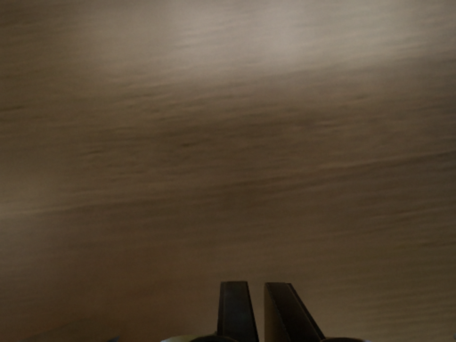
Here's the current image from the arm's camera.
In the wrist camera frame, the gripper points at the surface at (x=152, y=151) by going up.
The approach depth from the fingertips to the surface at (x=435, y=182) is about 44 millimetres.
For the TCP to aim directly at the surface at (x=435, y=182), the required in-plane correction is 80 millimetres right and 38 millimetres up.
